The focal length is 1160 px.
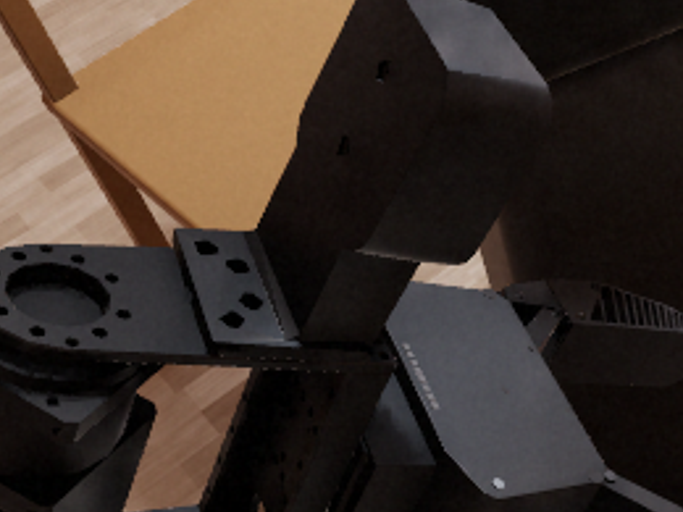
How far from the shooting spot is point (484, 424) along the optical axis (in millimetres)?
295

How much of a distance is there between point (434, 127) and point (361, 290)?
0.155 feet

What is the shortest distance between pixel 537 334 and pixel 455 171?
0.139m

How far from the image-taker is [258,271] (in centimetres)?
27.3

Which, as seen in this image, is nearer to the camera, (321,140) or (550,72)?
(321,140)

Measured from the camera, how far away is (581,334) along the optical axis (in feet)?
1.234

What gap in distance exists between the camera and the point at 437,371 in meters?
0.306

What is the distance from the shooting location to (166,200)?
1268 mm

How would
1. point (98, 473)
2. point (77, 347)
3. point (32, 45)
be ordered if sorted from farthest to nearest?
point (32, 45) → point (98, 473) → point (77, 347)

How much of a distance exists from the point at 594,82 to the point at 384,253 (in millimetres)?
448

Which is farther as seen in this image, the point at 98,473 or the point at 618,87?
the point at 618,87

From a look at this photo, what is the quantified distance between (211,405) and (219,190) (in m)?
0.496

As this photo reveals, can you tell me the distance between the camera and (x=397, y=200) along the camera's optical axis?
23.2 cm

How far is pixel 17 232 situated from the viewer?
2033mm

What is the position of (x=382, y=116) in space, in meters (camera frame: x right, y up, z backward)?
(0.009, 0.028, -0.238)

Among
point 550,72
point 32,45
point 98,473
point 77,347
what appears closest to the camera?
point 77,347

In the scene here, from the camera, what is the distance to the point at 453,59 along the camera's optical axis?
22.4cm

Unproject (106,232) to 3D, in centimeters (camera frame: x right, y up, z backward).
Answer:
(-37.3, 3.8, -197.3)

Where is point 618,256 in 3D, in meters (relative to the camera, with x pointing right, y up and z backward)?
(0.185, 0.000, -0.759)

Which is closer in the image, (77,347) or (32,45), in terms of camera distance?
(77,347)

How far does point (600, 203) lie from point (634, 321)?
1.136 ft

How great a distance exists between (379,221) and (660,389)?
2.279 ft

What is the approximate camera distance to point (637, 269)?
77.4 centimetres
